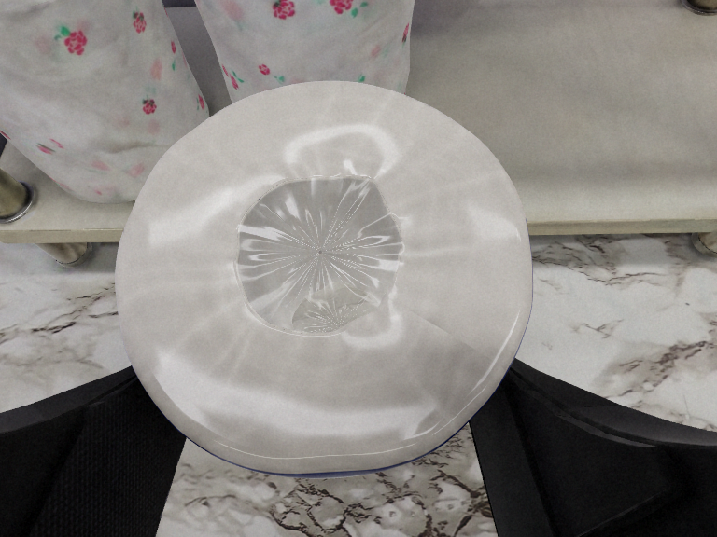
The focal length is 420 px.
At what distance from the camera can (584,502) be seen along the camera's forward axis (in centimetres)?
7.3

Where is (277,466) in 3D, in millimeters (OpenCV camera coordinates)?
(-17, 42, 88)

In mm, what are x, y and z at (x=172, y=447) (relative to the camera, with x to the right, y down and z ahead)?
(-55, 52, 121)

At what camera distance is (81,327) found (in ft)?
0.939

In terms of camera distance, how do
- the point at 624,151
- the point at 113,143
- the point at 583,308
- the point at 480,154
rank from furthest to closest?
the point at 583,308 > the point at 624,151 > the point at 113,143 > the point at 480,154

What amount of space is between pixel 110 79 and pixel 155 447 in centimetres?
16.3

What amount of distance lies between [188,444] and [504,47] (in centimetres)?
34.0

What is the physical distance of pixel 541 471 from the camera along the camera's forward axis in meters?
0.088

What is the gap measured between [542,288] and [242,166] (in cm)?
25.0

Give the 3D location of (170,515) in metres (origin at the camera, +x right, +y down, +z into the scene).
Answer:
(-0.112, 0.146, 0.243)

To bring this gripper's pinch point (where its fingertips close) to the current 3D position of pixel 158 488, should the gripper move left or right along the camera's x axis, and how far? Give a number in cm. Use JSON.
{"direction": "left", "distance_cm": 4.6}

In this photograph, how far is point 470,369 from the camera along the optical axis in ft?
0.304

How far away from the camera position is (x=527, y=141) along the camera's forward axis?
26.6cm

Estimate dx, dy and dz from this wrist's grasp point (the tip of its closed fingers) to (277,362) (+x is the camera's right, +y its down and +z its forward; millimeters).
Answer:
(-9, 0, -46)

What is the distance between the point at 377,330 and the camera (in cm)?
9.8

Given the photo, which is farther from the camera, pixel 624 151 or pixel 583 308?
pixel 583 308

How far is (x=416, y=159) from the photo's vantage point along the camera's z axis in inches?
4.40

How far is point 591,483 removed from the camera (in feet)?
0.233

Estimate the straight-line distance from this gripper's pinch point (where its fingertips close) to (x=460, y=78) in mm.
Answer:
224

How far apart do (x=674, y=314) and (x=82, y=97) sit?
14.45 inches

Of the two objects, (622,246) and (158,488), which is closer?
(158,488)

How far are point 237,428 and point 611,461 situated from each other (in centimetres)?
6.9

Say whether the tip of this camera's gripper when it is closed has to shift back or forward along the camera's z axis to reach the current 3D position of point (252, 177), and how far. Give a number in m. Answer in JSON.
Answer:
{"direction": "back", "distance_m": 0.030}

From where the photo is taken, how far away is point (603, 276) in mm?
304

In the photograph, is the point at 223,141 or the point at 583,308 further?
the point at 583,308

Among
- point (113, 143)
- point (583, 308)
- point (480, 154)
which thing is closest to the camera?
point (480, 154)

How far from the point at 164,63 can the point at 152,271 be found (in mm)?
160
